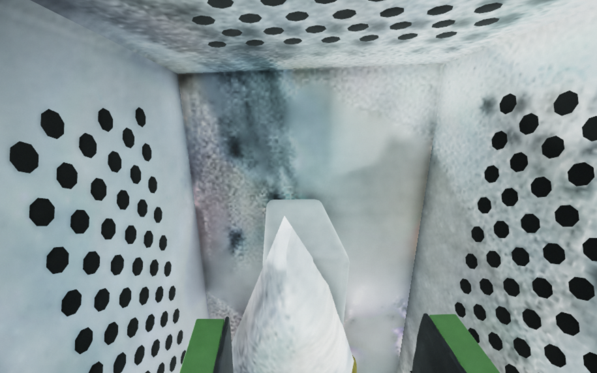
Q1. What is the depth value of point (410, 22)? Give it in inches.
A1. 3.9 inches

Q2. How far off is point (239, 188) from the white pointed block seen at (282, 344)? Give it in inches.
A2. 3.7 inches

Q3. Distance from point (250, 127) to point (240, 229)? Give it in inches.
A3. 2.2 inches

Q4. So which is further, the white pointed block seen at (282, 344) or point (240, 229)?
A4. Point (240, 229)

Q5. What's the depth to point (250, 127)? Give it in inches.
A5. 6.0 inches

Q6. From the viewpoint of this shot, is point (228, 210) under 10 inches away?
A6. Yes

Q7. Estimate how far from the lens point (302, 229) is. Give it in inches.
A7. 4.7 inches

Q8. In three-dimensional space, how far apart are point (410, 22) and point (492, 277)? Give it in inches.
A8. 4.0 inches

